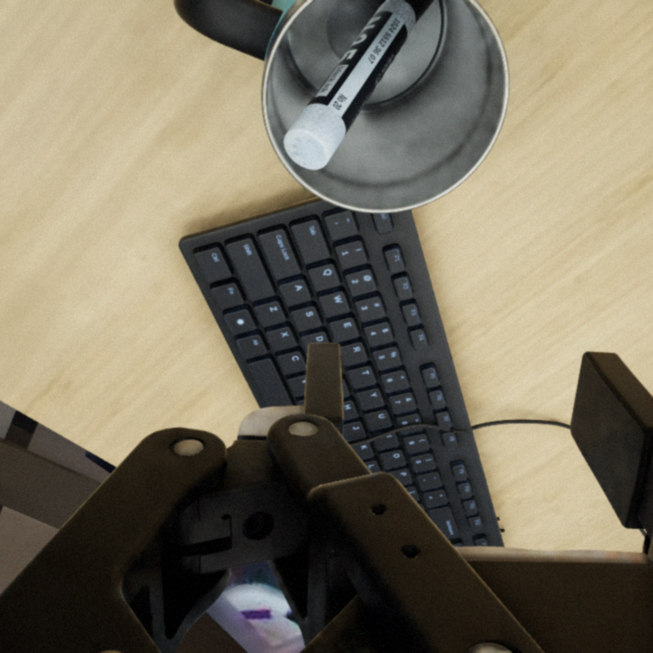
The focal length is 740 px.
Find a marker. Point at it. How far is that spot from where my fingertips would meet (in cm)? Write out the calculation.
Where the fingertips would meet: pixel (454, 378), depth ≈ 17.3 cm
Marker: pixel (381, 50), depth ≈ 29.5 cm
Ahead = object depth − fingertip depth = 29.5 − 17.3 = 12.2 cm
Right of the fingertips ≈ -1.0 cm
Down from the fingertips ≈ -12.2 cm
Total distance = √(ahead² + right² + down²) = √(12.2² + (-1.0)² + (-12.2)²) = 17.3 cm
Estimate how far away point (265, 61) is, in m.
0.257
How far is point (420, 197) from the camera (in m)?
0.291
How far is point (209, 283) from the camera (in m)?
0.418
